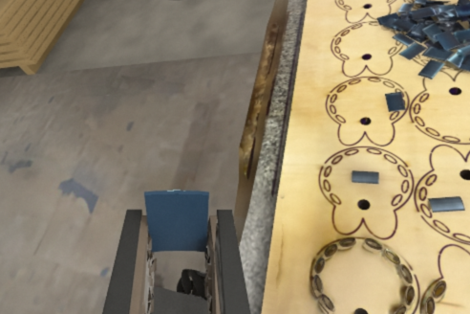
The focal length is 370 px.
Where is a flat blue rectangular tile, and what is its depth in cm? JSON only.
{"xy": [180, 215], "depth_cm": 9.3}
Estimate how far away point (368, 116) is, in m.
0.400
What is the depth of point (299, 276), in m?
0.331
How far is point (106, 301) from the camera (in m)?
0.081
